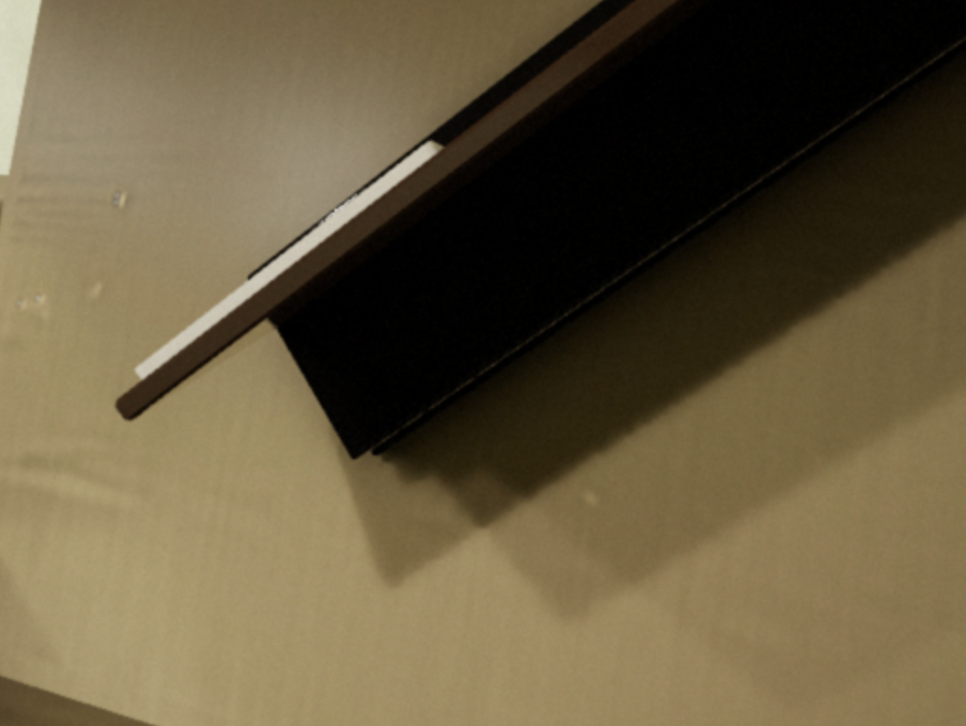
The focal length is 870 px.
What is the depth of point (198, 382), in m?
0.315
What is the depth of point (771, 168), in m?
0.235
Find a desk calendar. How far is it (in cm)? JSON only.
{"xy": [732, 19], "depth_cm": 24.3}
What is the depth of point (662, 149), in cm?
24.5
